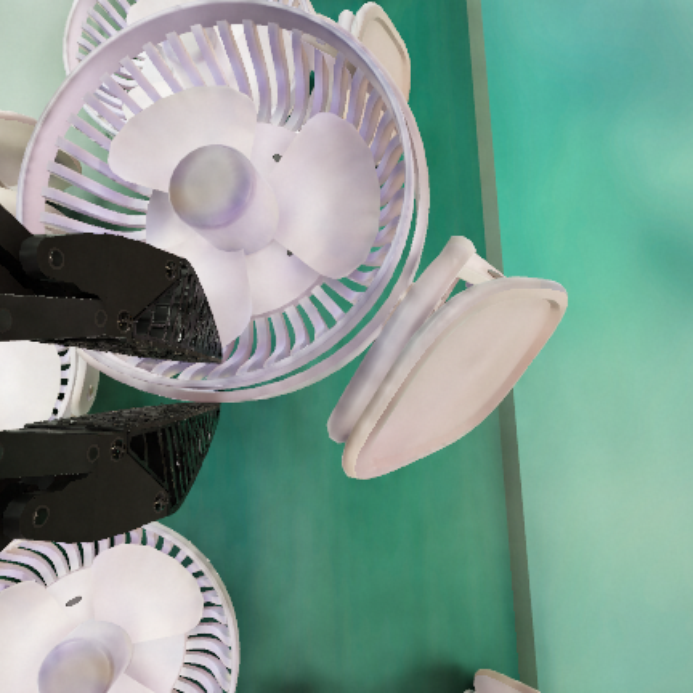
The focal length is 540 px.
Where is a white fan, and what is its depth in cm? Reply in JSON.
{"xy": [185, 151], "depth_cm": 22.4}
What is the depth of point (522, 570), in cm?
35.8
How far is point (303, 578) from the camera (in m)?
0.333
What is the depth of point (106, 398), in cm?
33.0
